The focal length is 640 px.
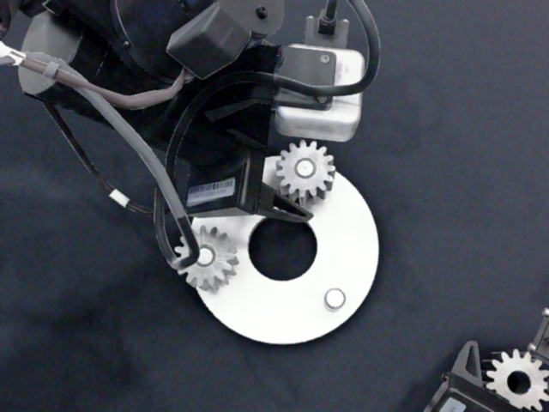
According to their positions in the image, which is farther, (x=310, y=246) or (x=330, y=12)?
(x=310, y=246)

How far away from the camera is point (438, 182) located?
471 mm

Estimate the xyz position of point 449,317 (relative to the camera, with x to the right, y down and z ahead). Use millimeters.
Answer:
(122, 78, 446)

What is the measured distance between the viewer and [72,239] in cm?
47.3

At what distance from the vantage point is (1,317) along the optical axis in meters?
0.461

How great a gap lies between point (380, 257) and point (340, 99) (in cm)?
17.6

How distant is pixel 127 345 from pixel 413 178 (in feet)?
0.789

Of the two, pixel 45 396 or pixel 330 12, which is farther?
pixel 45 396

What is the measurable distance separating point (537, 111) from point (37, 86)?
0.360 meters

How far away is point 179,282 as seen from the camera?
0.461m

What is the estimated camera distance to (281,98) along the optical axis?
306mm

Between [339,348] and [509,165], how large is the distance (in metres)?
0.185

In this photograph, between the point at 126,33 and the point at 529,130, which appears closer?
the point at 126,33

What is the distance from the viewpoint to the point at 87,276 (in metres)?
0.466

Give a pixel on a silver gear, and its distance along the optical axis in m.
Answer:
(321, 181), 0.440 m

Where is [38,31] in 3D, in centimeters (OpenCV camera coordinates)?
(-11.7, -8.6, 31.4)

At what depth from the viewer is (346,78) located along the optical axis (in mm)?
317

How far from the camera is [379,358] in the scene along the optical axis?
44.2 cm
